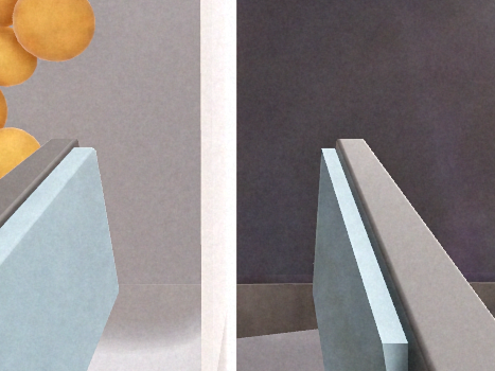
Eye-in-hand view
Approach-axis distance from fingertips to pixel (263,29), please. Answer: 0.092 m
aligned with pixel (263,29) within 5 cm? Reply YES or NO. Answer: YES
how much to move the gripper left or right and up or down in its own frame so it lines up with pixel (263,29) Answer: right by 0.010 m, up by 0.017 m
